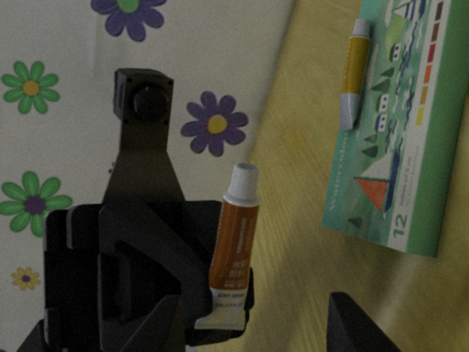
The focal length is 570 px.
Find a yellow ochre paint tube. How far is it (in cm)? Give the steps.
Location: (347, 103)
Opposite edges: (344, 129), (360, 35)
Apparent span = sqrt((360 - 344)^2 + (129 - 35)^2) = 95 px
Actual span ≈ 5.4 cm
Distance from the camera = focal length * actual span / apparent span = 570 * 5.4 / 95 = 32.4 cm
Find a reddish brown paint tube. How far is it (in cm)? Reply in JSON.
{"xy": [230, 234], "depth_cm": 18.6}
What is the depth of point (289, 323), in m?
0.416
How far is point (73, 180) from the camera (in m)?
0.582
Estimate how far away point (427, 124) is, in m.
0.258
